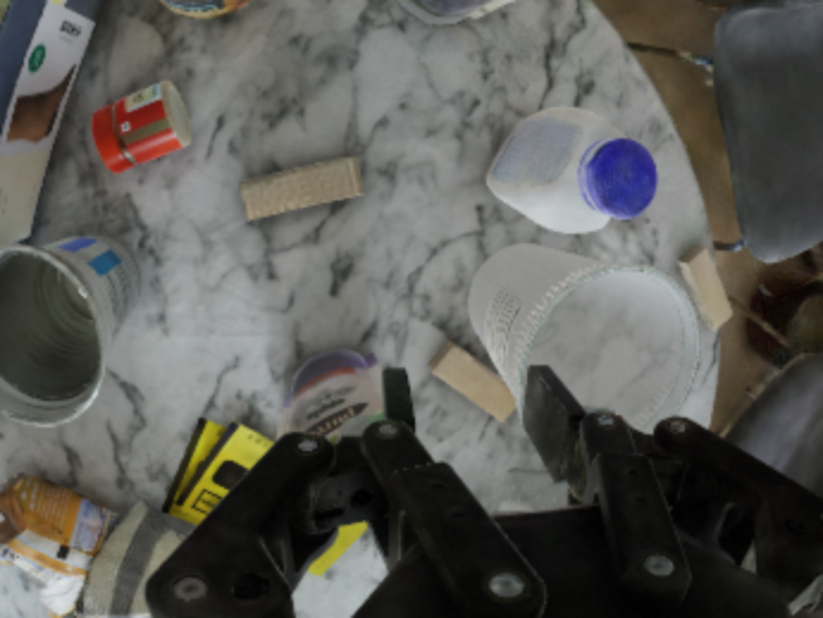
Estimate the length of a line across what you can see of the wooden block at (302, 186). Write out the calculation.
True span ≈ 7.6 cm
Edge pixels: (243, 200), (359, 174)
Span in the image = √((359 - 243)² + (200 - 174)²) = 119 px
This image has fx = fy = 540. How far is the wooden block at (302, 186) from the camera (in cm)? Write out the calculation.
Depth = focal length × true span / span in the image = 540 × 7.6 / 119 = 34.5 cm
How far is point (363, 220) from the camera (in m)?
0.359
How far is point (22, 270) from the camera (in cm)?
28.6
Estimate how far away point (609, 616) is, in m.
0.069
